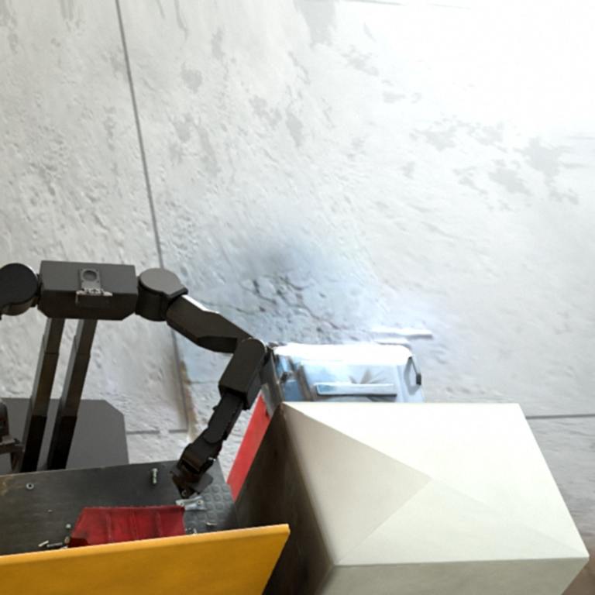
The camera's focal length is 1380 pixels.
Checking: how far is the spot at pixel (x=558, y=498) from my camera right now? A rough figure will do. Approximately 3.6 m
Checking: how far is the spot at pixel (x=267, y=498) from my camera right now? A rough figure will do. Approximately 3.7 m
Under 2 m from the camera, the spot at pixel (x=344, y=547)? No
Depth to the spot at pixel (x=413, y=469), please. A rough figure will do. Approximately 3.6 m
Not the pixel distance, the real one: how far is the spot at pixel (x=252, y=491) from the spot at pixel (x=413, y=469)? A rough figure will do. Approximately 0.5 m
